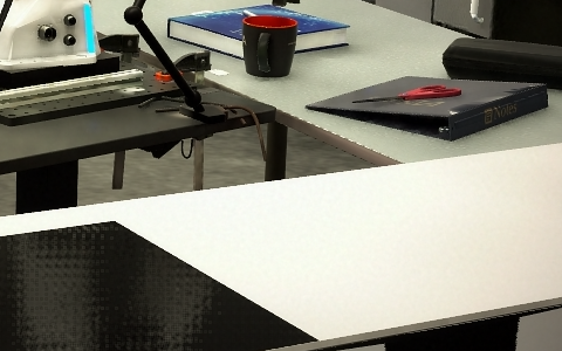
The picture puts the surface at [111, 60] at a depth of 314cm.
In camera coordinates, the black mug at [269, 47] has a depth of 332cm.
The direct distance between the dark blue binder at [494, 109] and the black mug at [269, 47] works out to 41cm.
